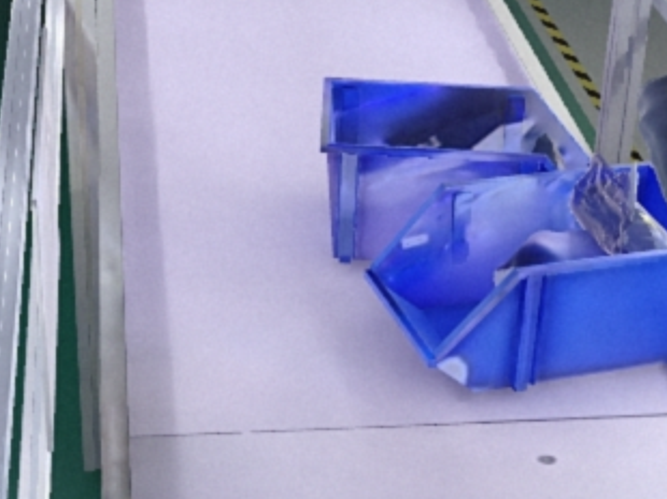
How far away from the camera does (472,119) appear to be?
2.126 meters

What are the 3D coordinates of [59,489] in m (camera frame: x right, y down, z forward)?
(-0.378, 0.332, 2.365)

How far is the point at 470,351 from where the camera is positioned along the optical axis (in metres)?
1.737

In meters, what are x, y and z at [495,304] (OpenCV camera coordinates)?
(0.163, 0.055, 1.707)

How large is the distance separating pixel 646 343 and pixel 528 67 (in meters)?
0.859

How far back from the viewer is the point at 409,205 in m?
1.980

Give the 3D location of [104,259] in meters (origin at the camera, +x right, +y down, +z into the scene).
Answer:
(-0.265, 0.012, 1.999)

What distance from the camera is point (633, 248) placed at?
5.914 ft

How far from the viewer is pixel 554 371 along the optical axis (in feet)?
5.868

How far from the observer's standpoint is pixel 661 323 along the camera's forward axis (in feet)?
5.909

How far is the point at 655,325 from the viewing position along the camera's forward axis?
5.905 feet

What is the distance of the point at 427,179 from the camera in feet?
6.435

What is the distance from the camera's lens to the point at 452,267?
190.6cm

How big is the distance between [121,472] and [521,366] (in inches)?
16.80
